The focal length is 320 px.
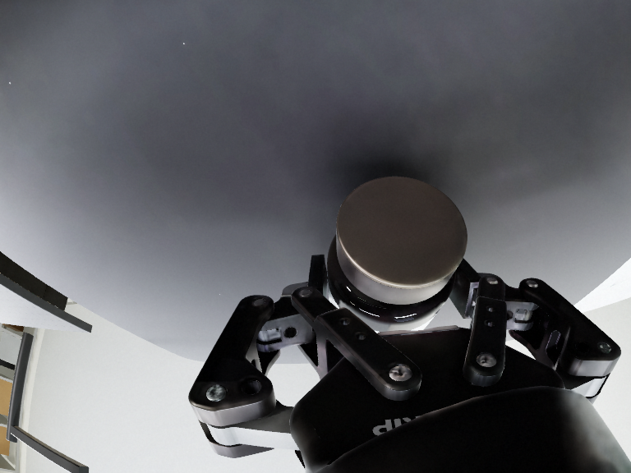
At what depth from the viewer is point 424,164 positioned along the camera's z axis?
5.88 inches

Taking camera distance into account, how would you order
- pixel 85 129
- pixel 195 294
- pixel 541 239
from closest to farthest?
pixel 85 129 → pixel 541 239 → pixel 195 294

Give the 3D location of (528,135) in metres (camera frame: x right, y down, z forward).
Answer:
(0.105, -0.050, 0.128)

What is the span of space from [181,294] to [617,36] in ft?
1.19

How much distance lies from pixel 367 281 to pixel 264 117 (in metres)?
0.08

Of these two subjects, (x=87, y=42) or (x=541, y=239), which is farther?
(x=541, y=239)

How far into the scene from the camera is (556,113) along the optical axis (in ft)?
0.38

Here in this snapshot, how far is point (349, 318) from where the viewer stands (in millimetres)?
102

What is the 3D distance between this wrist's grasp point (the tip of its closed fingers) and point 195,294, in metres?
0.19

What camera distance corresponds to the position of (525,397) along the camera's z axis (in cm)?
4.1

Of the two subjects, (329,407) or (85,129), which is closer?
(329,407)

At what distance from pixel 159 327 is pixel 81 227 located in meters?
0.24

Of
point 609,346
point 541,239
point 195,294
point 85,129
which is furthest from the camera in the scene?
point 195,294

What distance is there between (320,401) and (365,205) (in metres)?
0.08

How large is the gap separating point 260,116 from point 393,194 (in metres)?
0.07

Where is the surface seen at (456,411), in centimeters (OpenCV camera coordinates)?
(2.3, 2.9, 4.4)

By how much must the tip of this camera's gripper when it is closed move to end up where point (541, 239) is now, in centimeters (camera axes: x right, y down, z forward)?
(14.0, -1.3, 3.3)

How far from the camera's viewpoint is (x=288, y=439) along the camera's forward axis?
75 millimetres

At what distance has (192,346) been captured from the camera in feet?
1.56

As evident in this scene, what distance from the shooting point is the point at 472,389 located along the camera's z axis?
2.93 inches

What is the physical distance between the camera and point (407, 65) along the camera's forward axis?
0.10 meters

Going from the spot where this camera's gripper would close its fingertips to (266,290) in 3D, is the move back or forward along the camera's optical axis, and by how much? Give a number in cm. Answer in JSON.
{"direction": "forward", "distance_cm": 9.8}

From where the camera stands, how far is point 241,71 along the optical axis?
107mm

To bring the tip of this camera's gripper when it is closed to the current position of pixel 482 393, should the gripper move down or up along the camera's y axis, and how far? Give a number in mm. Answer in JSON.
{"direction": "down", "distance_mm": 28}

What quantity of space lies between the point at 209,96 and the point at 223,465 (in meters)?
1.57

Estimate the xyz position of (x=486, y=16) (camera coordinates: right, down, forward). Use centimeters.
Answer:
(6.1, -7.8, 8.3)

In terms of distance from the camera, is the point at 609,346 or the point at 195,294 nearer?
the point at 609,346
